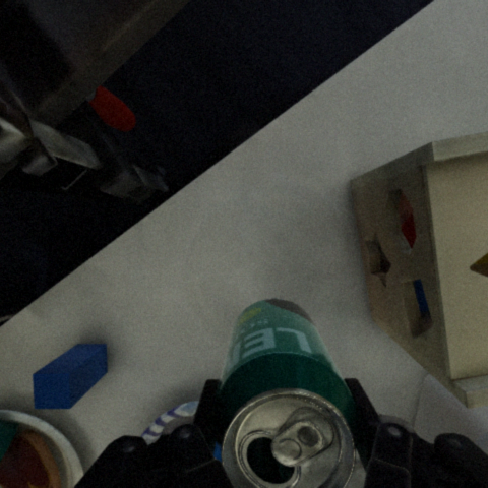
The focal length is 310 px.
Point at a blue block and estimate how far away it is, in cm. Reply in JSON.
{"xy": [77, 367], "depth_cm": 25.6}
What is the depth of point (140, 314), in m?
0.301
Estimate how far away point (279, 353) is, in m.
0.136
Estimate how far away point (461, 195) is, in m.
0.163
